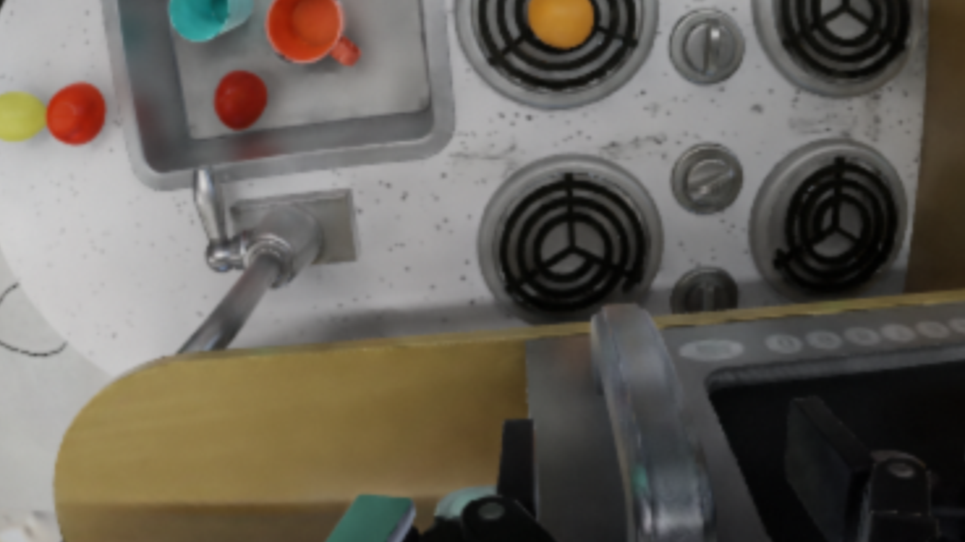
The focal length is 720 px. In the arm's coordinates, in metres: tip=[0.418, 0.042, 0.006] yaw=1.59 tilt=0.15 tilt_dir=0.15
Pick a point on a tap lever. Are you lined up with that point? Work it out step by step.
Tap lever: pixel (213, 208)
Spot straight below the gripper: (622, 311)
Offset right in the image: about -0.238 m
Offset up in the image: about -0.017 m, after correcting for the viewing angle (in raw pixels, the point is above the landing spot)
Image right, in the arm's axes = (cos(yaw), sin(yaw)) = (cos(1.59), sin(1.59)) = (-0.019, 1.000)
Image up, in the arm's axes = (-sin(yaw), cos(yaw)) = (-1.000, -0.019)
Move = offset right * image right + offset up * image up = -0.238 * (-0.019, 1.000) + (-0.017) * (-1.000, -0.019) = (0.022, -0.238) m
New position = tip + move = (0.418, 0.042) + (0.022, -0.238) = (0.440, -0.196) m
Length of the move = sqrt(0.022^2 + (-0.238)^2) = 0.239 m
Lined up (within 0.02 m)? 0.239 >= 0.02, so no
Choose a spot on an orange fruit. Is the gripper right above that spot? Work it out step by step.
Orange fruit: pixel (550, 6)
Spot straight below the gripper: (622, 311)
Offset right in the image: about -0.005 m
Offset up in the image: about 0.089 m
Image right, in the arm's axes = (cos(yaw), sin(yaw)) = (cos(1.59), sin(1.59)) = (-0.019, 1.000)
Image up, in the arm's axes = (-sin(yaw), cos(yaw)) = (-1.000, -0.019)
Move = offset right * image right + offset up * image up = -0.005 * (-0.019, 1.000) + 0.089 * (-1.000, -0.019) = (-0.089, -0.007) m
New position = tip + move = (0.418, 0.042) + (-0.089, -0.007) = (0.329, 0.035) m
Length of the move = sqrt((-0.089)^2 + (-0.007)^2) = 0.089 m
Lined up (within 0.02 m)? 0.089 >= 0.02, so no
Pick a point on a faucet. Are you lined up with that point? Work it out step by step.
Faucet: pixel (228, 312)
Spot straight below the gripper: (622, 311)
Offset right in the image: about -0.191 m
Offset up in the image: about -0.046 m
Image right, in the arm's axes = (cos(yaw), sin(yaw)) = (cos(1.59), sin(1.59)) = (-0.019, 1.000)
Image up, in the arm's axes = (-sin(yaw), cos(yaw)) = (-1.000, -0.019)
Move = offset right * image right + offset up * image up = -0.191 * (-0.019, 1.000) + (-0.046) * (-1.000, -0.019) = (0.050, -0.190) m
New position = tip + move = (0.418, 0.042) + (0.050, -0.190) = (0.468, -0.148) m
Length of the move = sqrt(0.050^2 + (-0.190)^2) = 0.196 m
Lined up (within 0.02 m)? 0.196 >= 0.02, so no
